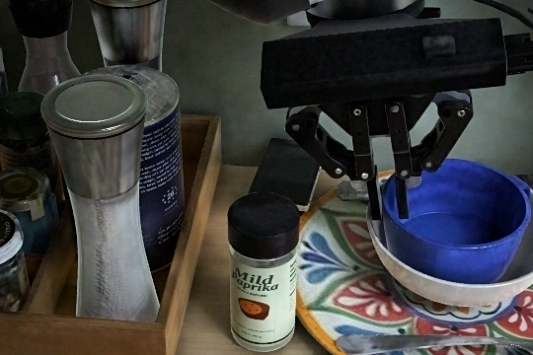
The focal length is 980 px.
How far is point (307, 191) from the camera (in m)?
0.811
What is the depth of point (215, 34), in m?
0.821
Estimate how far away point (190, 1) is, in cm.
80.5
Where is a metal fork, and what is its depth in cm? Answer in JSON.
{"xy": [351, 340], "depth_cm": 69.3}
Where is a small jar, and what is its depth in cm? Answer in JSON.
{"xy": [273, 292], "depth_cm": 67.2}
